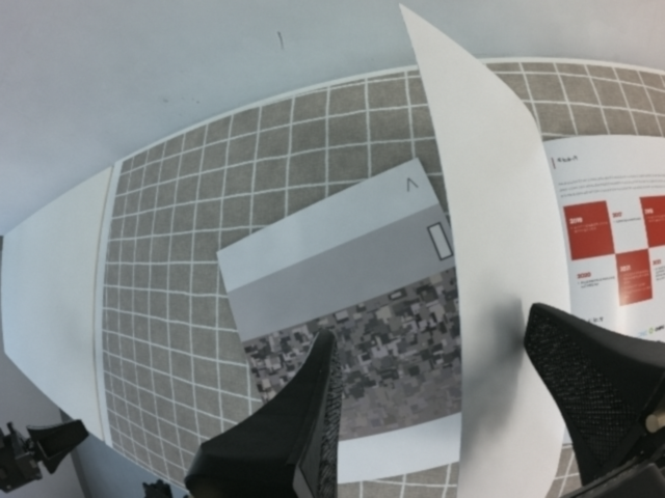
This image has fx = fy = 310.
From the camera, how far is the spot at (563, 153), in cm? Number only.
21.8

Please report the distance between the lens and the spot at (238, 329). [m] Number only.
0.317

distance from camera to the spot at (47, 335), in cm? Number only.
52.6

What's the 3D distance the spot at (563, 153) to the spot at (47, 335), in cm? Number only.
105.5

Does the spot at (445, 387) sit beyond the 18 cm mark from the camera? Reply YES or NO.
YES

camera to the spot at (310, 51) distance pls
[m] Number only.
0.267

